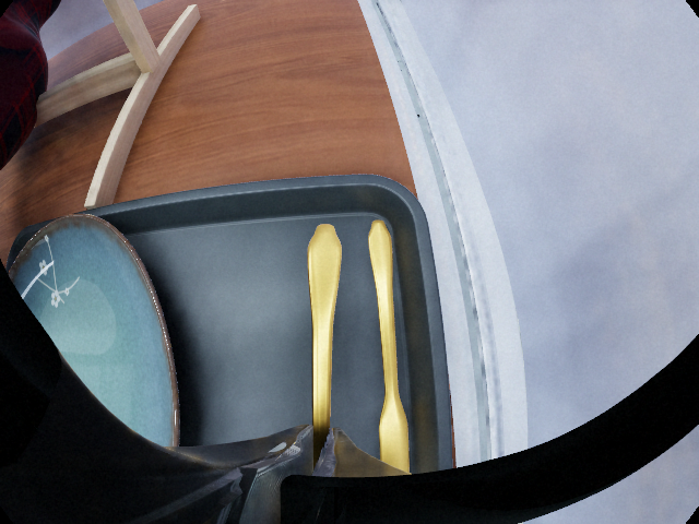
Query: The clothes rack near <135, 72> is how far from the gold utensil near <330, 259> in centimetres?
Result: The distance separating the gold utensil near <330, 259> and the clothes rack near <135, 72> is roughly 26.9 centimeters.
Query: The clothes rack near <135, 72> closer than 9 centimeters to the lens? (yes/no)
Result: no
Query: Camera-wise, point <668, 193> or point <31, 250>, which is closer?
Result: Between point <668, 193> and point <31, 250>, the one more in the foreground is point <668, 193>.
